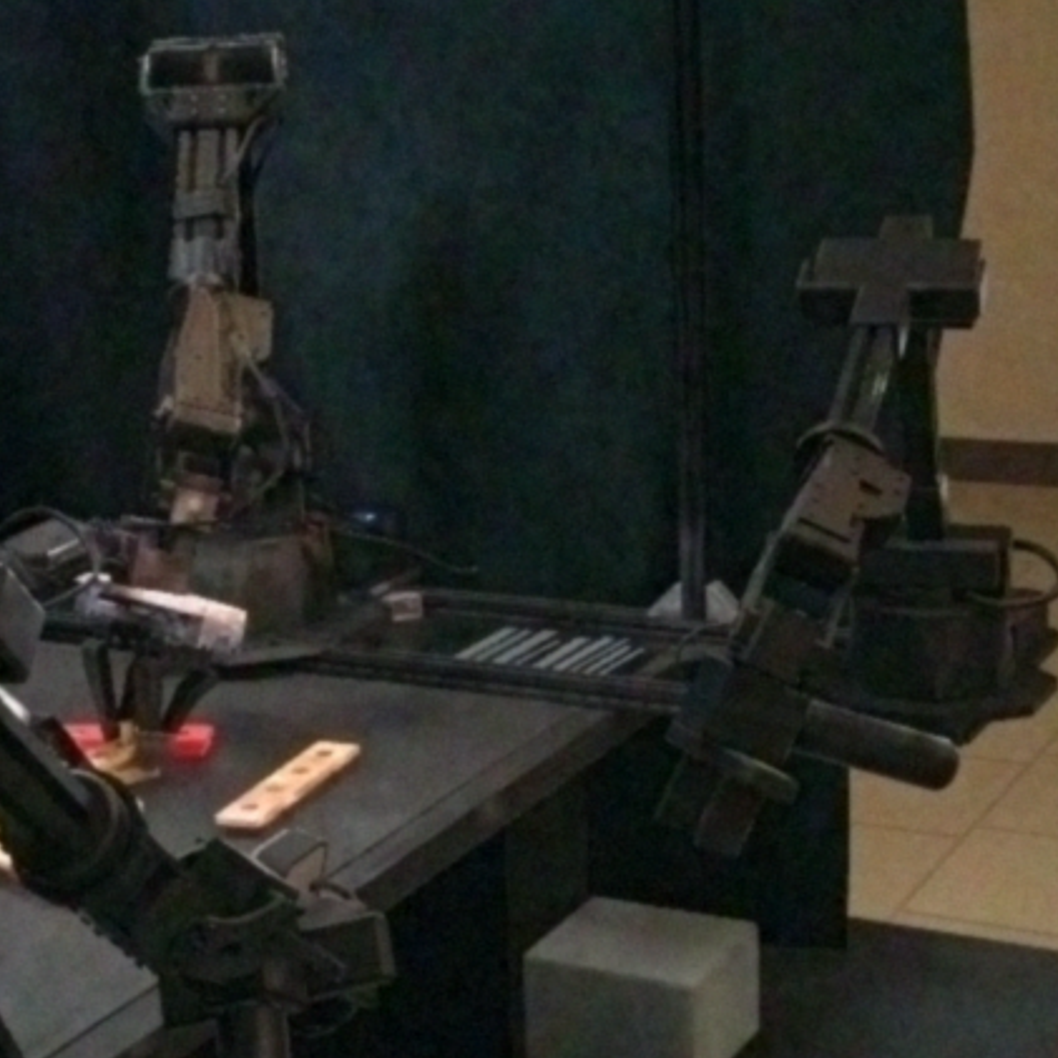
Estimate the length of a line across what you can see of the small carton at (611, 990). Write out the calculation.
True span ≈ 17.9 cm
Edge pixels: (523, 976), (758, 1015)
Span in the image = √((758 - 523)² + (1015 - 976)²) = 238 px
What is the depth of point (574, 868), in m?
1.903
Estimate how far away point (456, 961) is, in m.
2.110
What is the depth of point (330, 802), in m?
1.544
